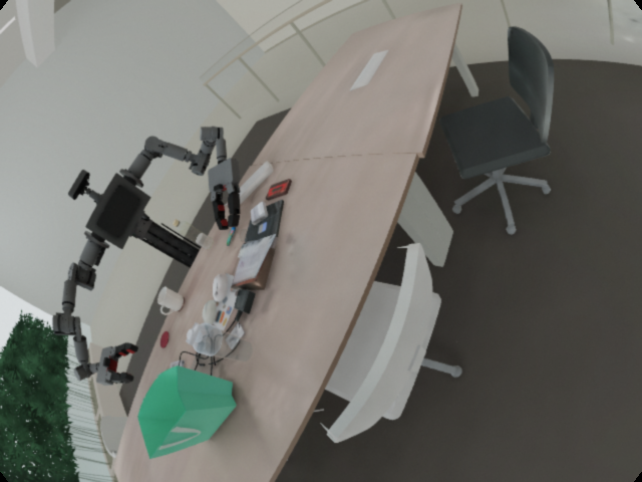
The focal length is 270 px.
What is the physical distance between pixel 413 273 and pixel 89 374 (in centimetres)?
149.8

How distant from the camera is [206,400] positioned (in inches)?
23.15

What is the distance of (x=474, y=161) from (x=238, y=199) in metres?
1.02

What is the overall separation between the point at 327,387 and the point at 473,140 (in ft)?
3.90

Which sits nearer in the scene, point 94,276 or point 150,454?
point 150,454

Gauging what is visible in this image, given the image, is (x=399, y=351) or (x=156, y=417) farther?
(x=156, y=417)

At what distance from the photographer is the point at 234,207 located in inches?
43.33

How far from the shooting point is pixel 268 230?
3.300ft

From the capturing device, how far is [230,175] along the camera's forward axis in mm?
1095

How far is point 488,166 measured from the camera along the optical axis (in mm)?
942

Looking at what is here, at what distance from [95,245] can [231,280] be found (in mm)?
824

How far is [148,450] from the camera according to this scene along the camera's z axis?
0.47 meters

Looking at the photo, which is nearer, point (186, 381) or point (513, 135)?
point (186, 381)

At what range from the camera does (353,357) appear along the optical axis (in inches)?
34.86

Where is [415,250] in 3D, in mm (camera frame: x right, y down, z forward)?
(177, 18, 487)

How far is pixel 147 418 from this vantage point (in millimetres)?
559

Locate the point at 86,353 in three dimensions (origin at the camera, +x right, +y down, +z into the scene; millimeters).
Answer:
(-1120, 540, 879)
